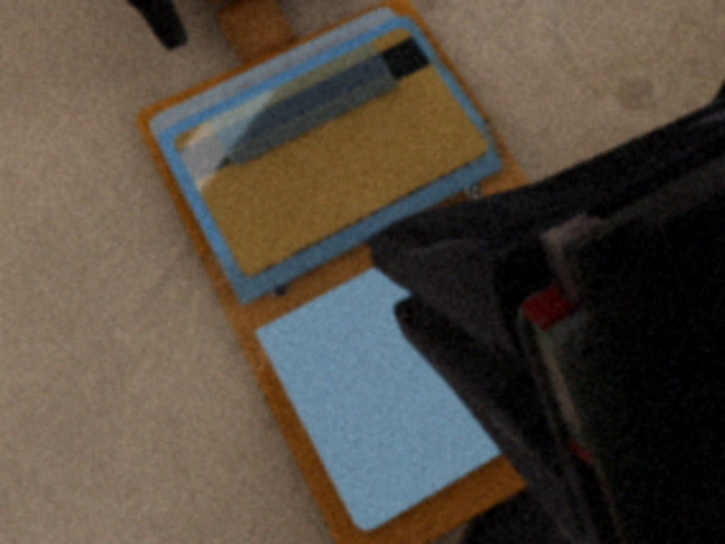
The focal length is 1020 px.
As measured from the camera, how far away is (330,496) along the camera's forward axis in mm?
295

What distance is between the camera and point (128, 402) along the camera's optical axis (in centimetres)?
31.1

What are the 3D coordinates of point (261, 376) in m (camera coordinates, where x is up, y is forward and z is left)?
(-0.030, 0.308, 0.030)

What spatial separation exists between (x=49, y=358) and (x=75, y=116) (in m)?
0.085

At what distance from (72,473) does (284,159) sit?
111 mm

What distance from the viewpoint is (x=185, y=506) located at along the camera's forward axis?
0.299m

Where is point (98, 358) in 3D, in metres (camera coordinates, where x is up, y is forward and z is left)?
(-0.026, 0.316, 0.081)

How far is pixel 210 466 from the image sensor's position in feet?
0.995

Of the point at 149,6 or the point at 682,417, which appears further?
the point at 149,6

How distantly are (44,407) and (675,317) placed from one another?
210mm

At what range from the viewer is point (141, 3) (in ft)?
0.969

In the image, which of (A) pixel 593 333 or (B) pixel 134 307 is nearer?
(A) pixel 593 333

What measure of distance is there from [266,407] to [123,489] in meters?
0.046

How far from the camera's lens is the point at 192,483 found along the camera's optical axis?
11.87 inches

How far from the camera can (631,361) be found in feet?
0.550

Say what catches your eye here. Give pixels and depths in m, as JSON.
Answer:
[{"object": "yellow card holder", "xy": [320, 376], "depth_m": 0.305}]

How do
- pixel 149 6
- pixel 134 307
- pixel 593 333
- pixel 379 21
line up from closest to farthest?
pixel 593 333
pixel 149 6
pixel 134 307
pixel 379 21

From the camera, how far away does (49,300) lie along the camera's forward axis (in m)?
0.323
